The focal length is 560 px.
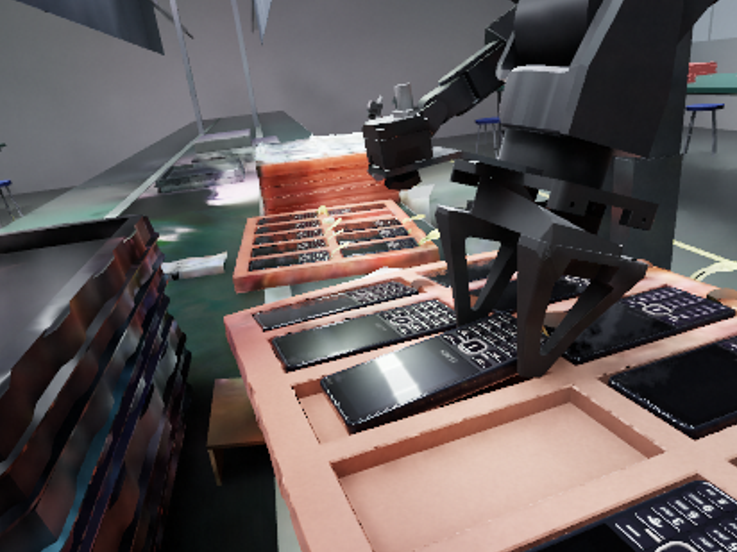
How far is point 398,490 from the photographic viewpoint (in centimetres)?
23.8

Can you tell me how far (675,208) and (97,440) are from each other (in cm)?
79.5

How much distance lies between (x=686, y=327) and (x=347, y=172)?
103.3 cm

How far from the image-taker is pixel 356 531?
204mm

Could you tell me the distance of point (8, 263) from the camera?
1.563ft

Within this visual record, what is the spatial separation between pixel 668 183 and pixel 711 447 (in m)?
0.65

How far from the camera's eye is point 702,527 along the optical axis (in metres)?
0.19

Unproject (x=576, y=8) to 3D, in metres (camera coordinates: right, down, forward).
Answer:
(0.094, -0.120, 0.256)

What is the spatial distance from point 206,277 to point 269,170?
0.39 metres

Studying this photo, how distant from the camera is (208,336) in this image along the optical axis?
0.72 metres

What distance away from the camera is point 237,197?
1656mm

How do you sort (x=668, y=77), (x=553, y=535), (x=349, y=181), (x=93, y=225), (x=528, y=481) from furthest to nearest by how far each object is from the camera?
1. (x=349, y=181)
2. (x=93, y=225)
3. (x=668, y=77)
4. (x=528, y=481)
5. (x=553, y=535)

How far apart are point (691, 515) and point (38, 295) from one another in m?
0.40

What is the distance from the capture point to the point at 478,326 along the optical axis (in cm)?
33.9

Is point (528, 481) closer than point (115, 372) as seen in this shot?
Yes

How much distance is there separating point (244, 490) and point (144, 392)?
0.11 m

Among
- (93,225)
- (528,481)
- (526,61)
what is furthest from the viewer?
(93,225)

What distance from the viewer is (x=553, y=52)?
0.28 m

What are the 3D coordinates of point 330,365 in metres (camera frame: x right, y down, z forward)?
(-0.023, 0.054, 0.331)

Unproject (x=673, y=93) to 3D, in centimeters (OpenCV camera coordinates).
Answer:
(40.6, -24.1, 74.4)

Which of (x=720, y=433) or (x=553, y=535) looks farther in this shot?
(x=720, y=433)

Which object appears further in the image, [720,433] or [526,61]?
[526,61]

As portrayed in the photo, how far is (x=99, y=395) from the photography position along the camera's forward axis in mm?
308
